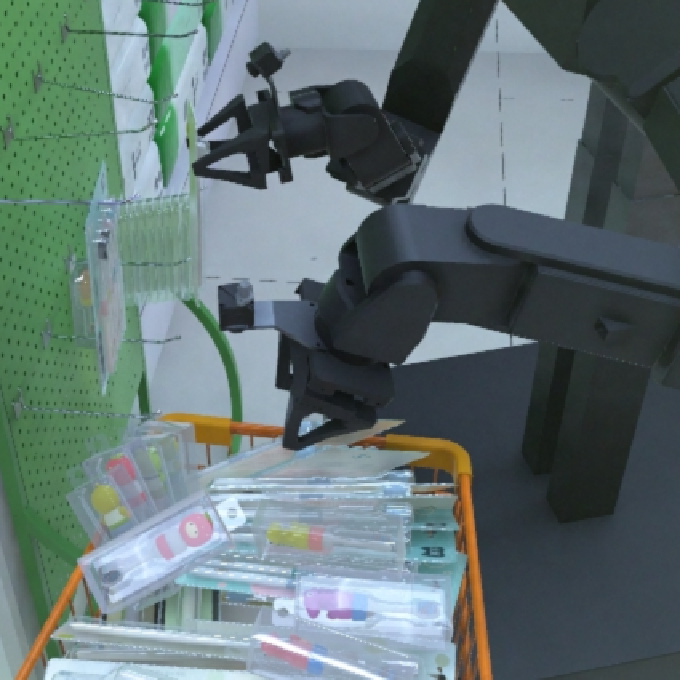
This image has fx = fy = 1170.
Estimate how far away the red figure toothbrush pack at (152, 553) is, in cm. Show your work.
Actual size: about 14.2 cm
Opposite edges: (91, 589), (238, 505)
Size in pixels = sqrt((238 - 91)^2 + (589 - 505)^2) = 169 px
Depth = focal length * actual size / size in pixels = 1170 * 14.2 / 169 = 98.3 cm
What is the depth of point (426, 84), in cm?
145.5
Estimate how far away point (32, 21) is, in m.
1.378
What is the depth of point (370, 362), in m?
0.848
